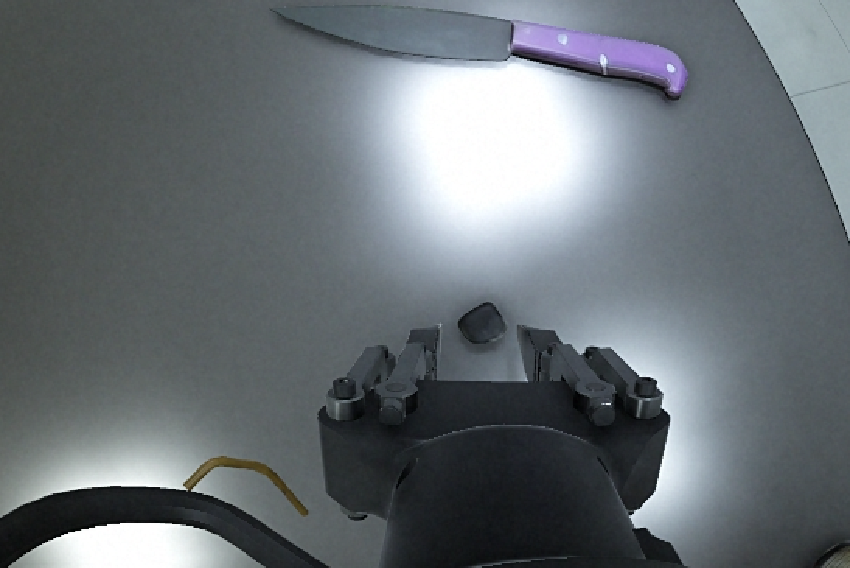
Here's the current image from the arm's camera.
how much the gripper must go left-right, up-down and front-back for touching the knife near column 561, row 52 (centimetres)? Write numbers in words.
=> right by five centimetres; up by fifteen centimetres; forward by six centimetres
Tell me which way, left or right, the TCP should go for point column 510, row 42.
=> right
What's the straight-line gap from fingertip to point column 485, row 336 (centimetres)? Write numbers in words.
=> one centimetre
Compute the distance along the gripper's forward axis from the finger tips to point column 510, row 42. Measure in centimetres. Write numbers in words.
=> six centimetres
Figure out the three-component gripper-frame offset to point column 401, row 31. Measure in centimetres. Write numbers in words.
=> left by five centimetres; up by sixteen centimetres; forward by seven centimetres
